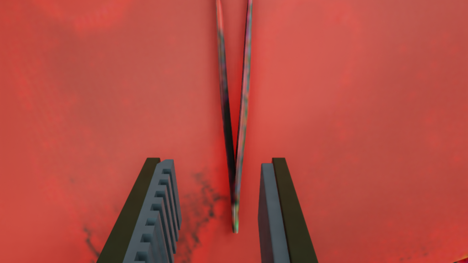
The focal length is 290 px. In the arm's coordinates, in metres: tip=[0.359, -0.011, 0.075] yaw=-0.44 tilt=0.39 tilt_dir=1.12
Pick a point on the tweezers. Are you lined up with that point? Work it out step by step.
Tweezers: at (236, 190)
Going straight down, the gripper lands at: (222, 153)
Offset right in the image ≈ 0.005 m
Offset up in the image ≈ -0.014 m
Image right, in the arm's axes = (cos(yaw), sin(yaw)) = (cos(-0.44), sin(-0.44)) = (0.905, -0.426)
Image up, in the arm's axes = (-sin(yaw), cos(yaw)) = (0.426, 0.905)
Move = offset right × image right + offset up × image up = 0.005 × (0.905, -0.426) + (-0.014) × (0.426, 0.905) = (-0.001, -0.015) m
Target = tip + move = (0.359, -0.011) + (-0.001, -0.015) = (0.358, -0.026) m
Distance to move = √((-0.001)² + (-0.015)²) = 0.015 m
Lined up (within 0.02 m)? 0.015 < 0.02, so yes
